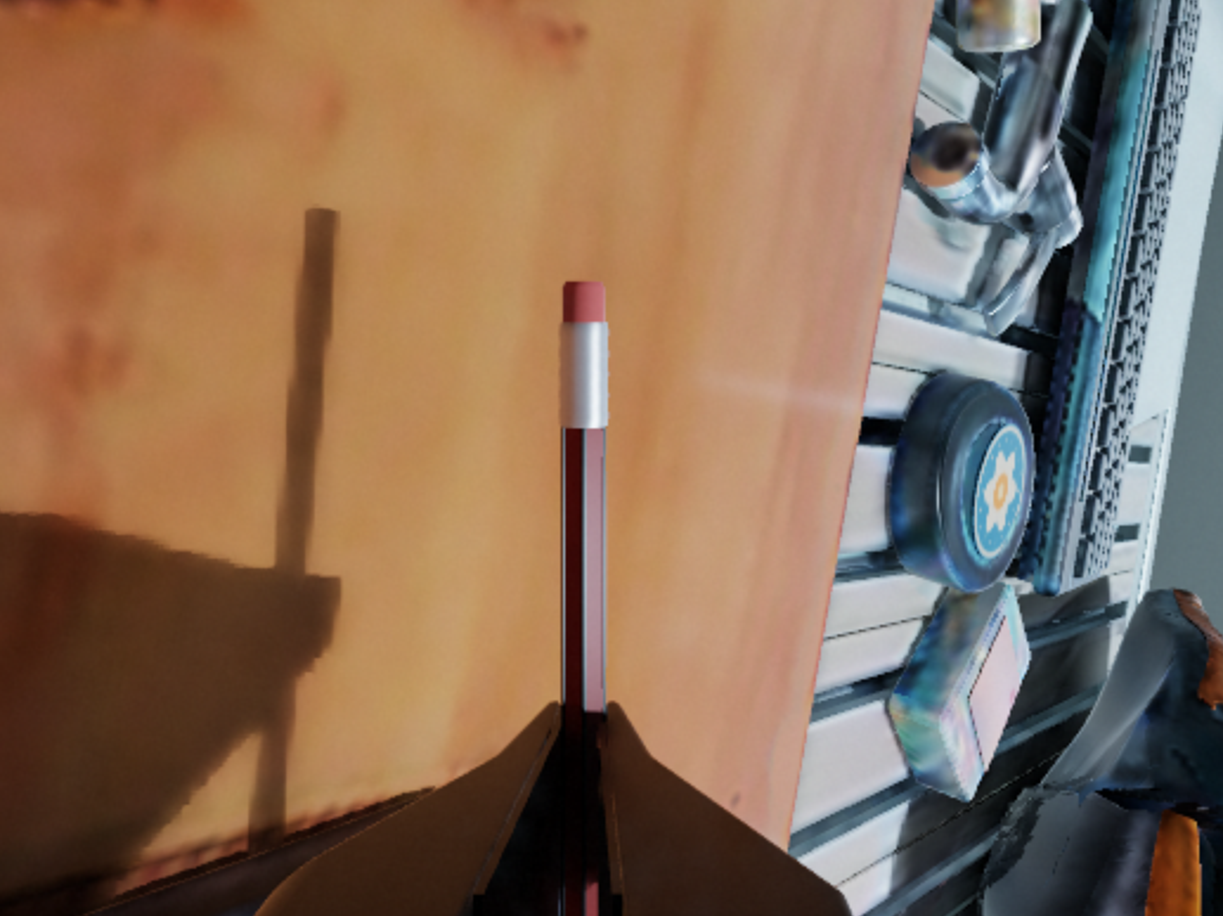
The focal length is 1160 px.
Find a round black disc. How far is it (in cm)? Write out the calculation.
Location: (961, 500)
Opposite edges: (941, 584), (982, 378)
Size in the image = √((982 - 941)² + (584 - 378)²) = 210 px
True size ≈ 7.2 cm
Depth = focal length · true size / size in the image = 1160 · 7.2 / 210 = 39.8 cm
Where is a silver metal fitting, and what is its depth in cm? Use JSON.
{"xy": [971, 188], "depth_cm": 36.8}
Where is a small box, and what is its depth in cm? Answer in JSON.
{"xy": [956, 723], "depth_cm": 40.9}
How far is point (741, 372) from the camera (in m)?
0.30
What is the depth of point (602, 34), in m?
0.25
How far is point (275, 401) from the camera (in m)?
0.19
